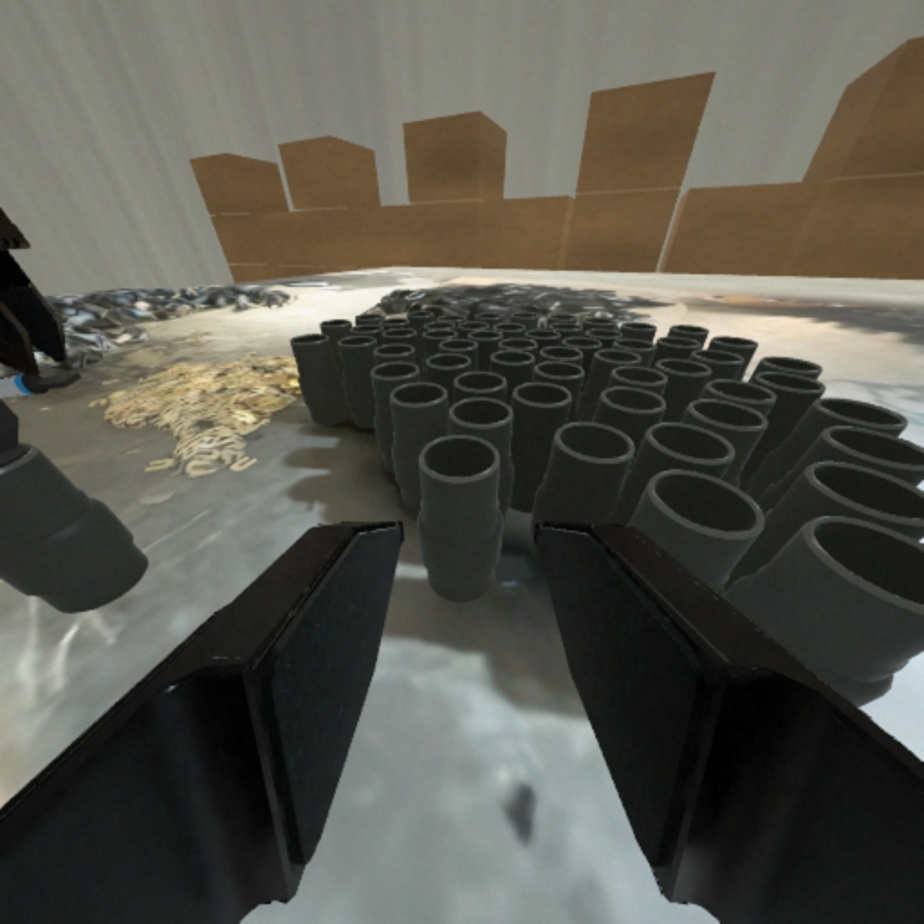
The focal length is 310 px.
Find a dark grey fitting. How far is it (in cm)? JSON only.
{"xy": [448, 524], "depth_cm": 8.0}
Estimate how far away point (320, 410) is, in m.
0.191
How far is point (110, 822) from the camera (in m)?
0.019
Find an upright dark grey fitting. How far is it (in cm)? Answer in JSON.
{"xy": [329, 394], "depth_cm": 18.7}
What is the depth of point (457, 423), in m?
0.095
